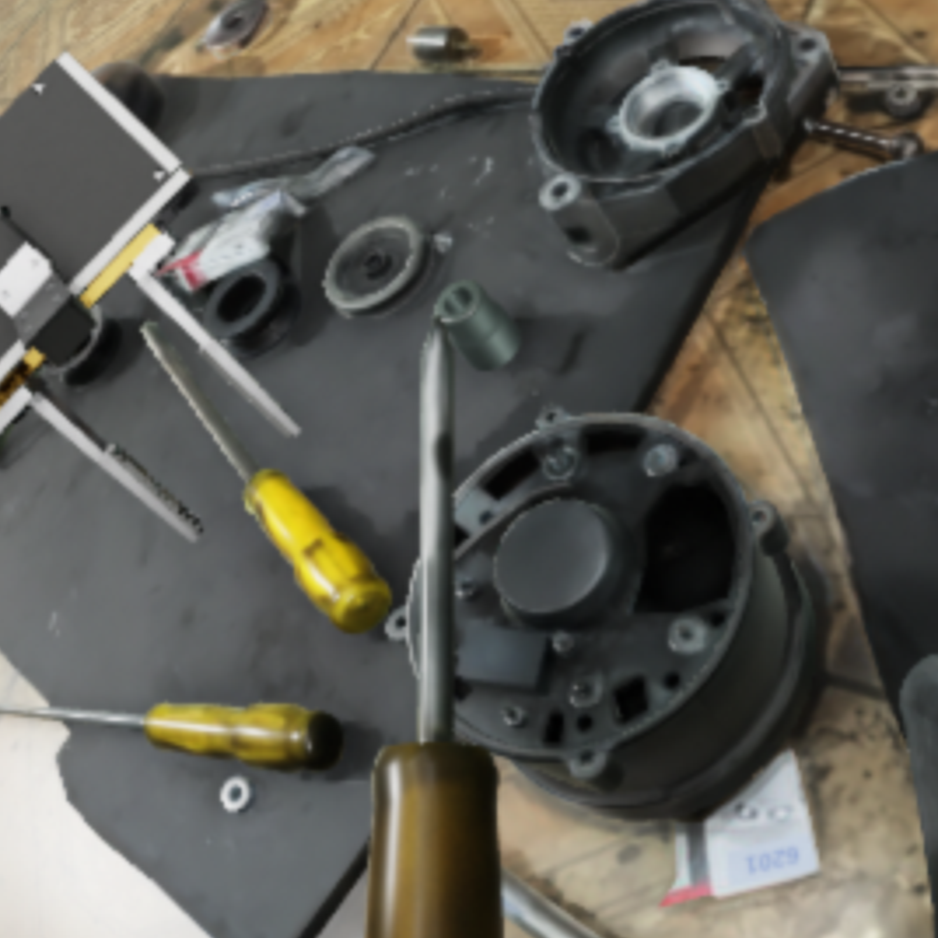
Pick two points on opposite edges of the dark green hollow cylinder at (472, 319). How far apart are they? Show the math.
Actual size ≈ 4.5 cm
Endpoints: (443, 290), (510, 358)
Apparent size = sqrt((510 - 443)^2 + (358 - 290)^2) = 95 px
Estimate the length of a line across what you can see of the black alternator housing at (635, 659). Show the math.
Actual size ≈ 14.1 cm
Endpoints: (635, 413), (635, 822)
Apparent size = 822 - 413 = 409 px
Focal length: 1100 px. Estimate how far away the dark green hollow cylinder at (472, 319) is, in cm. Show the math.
Distance from the camera = focal length * actual size / apparent size = 1100 * 4.5 / 95 = 52.1 cm
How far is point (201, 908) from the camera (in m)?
0.45
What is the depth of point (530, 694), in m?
0.33
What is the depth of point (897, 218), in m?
0.43
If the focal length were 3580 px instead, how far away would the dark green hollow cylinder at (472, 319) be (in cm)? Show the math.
Distance from the camera = focal length * actual size / apparent size = 3580 * 4.5 / 95 = 169.6 cm
